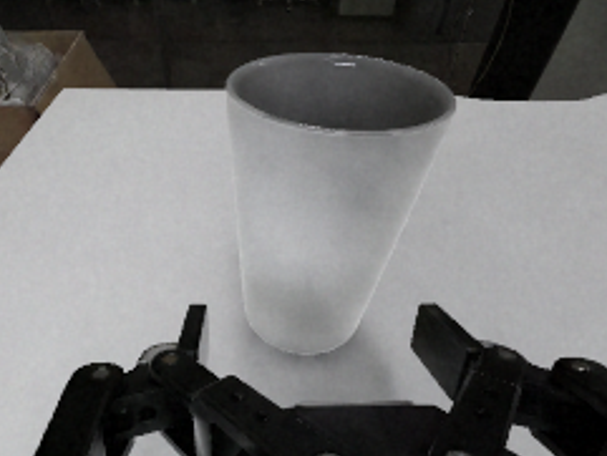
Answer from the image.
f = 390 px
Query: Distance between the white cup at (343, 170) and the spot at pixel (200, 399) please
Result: 8.4 cm
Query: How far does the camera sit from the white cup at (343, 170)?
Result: 13.3 cm
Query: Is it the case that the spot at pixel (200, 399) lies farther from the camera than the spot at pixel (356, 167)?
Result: No
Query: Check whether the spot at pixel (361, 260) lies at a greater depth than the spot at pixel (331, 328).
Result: No
